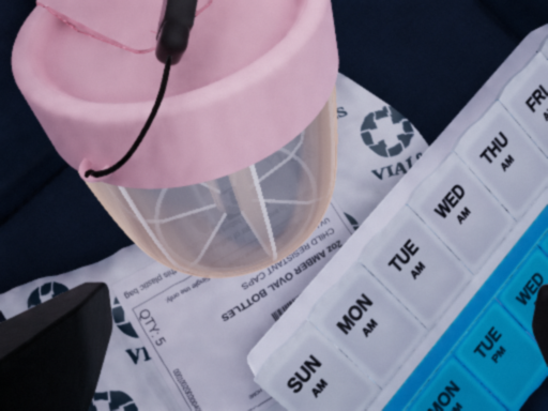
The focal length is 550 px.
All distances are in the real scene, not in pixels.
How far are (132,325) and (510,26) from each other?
0.822 ft

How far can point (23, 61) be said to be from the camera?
146mm

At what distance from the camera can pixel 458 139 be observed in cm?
19.6

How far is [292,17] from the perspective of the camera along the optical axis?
0.146 meters

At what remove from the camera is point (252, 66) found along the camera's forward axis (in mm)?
128

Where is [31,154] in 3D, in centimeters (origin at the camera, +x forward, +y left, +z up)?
(23.8, 10.5, 2.2)

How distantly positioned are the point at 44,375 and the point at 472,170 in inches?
6.34

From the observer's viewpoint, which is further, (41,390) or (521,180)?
(521,180)

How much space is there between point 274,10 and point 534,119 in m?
0.112

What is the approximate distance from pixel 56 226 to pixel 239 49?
160mm

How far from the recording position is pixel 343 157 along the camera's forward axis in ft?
0.759

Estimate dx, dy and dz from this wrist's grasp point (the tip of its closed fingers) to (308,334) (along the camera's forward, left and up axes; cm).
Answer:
(7.6, -0.2, -2.3)

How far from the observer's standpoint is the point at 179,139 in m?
0.129

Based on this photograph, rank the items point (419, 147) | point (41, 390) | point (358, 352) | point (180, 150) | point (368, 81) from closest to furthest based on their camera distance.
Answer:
point (41, 390), point (180, 150), point (358, 352), point (419, 147), point (368, 81)

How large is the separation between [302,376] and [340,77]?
12.6cm

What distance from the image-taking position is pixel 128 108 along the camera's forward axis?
4.94 inches

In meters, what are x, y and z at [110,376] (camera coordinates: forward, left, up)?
(0.212, 0.063, -0.066)

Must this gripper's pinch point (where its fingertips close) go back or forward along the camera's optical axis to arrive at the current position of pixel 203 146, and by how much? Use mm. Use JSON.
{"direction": "forward", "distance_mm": 27}

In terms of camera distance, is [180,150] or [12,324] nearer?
[12,324]

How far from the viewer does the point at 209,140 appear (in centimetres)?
13.1

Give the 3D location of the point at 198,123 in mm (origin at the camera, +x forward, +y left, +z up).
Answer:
(127, 17, 19)

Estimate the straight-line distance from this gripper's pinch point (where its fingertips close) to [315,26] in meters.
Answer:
0.071

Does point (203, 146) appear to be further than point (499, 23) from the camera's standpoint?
No

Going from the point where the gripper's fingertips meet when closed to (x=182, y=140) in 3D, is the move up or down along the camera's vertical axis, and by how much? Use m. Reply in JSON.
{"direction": "up", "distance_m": 0.035}

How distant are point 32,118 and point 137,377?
0.362 feet

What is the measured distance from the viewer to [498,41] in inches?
11.74

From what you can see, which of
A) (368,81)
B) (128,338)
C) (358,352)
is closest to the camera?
(358,352)
